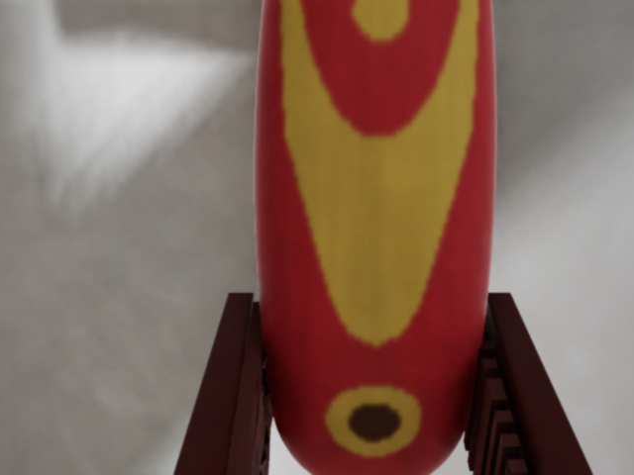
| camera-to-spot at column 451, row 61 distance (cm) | 8.4 |
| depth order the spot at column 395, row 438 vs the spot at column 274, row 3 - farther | spot at column 395, row 438 |
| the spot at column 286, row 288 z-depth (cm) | 9.7 |
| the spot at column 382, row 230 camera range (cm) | 9.0 |
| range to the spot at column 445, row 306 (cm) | 9.6 |
